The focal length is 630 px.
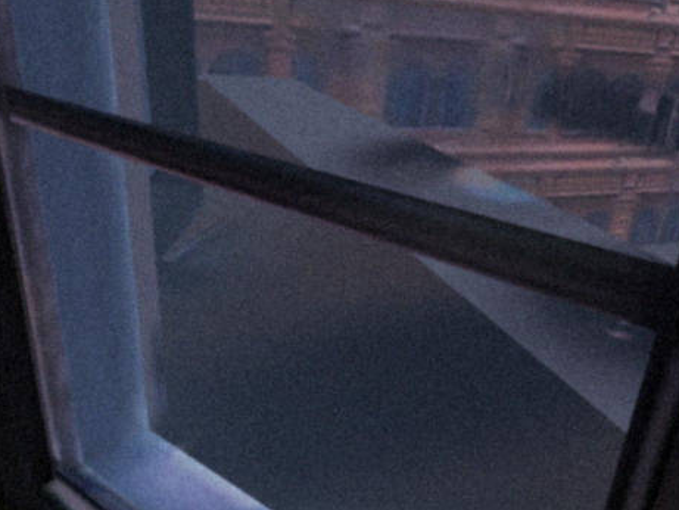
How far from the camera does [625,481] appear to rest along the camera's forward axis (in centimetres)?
14.9

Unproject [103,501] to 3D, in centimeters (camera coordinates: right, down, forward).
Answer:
(-13.2, 14.0, 35.9)

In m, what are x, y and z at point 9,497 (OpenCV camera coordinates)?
(-0.209, 0.156, 0.411)

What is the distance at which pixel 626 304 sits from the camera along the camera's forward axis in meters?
0.14

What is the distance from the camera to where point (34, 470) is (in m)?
0.38

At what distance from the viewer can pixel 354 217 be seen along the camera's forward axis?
0.19m

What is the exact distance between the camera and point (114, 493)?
36.6cm

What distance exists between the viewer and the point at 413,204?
0.17 metres

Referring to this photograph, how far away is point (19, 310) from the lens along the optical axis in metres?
0.35

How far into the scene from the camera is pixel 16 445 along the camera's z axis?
0.38m

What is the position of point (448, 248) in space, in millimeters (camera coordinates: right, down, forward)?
(30, -2, 171)

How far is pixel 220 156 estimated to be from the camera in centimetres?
22.2
